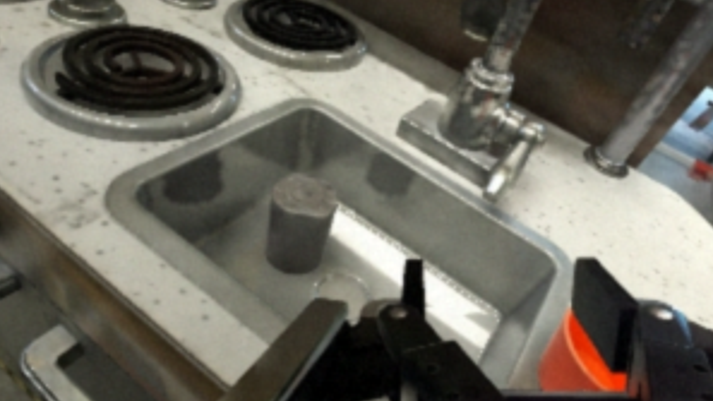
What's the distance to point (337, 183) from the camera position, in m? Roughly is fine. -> About 0.39 m from the camera.
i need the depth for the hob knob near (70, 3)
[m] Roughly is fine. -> Roughly 0.38 m from the viewpoint.
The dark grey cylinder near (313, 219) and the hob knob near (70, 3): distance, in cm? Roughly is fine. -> Around 26 cm.
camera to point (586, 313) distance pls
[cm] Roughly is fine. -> Estimated at 14 cm.
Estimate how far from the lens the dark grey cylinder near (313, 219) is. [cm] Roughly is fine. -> Roughly 30 cm.
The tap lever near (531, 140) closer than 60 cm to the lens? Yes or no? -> yes
